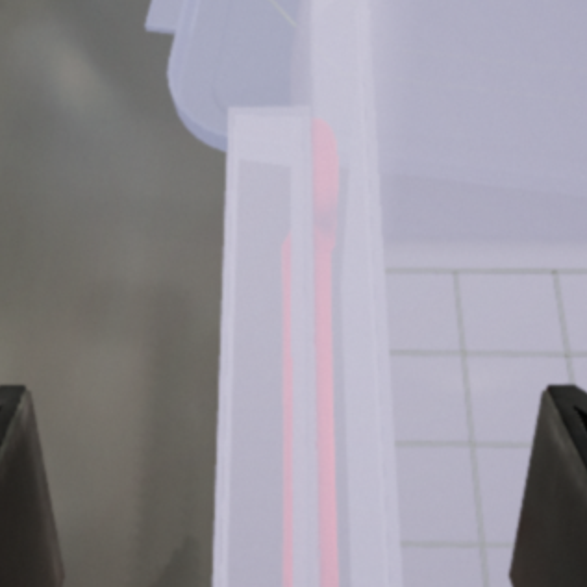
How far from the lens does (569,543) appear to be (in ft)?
0.240

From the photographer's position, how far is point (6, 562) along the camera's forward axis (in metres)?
0.072

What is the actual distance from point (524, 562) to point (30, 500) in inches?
1.99

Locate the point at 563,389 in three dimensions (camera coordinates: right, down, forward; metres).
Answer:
(0.026, 0.009, 0.078)

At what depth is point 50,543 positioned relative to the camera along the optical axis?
0.280 feet

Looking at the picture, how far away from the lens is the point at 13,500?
73 mm

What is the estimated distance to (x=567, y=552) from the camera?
74 mm

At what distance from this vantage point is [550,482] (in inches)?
3.05

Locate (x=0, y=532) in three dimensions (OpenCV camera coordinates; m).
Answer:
(-0.025, 0.021, 0.070)

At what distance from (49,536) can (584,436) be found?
54mm

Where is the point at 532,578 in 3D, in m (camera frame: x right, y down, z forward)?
(0.024, 0.029, 0.084)

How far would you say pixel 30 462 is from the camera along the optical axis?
0.256 ft

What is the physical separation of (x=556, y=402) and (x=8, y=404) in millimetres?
52

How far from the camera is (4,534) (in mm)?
71

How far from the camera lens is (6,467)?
71 mm
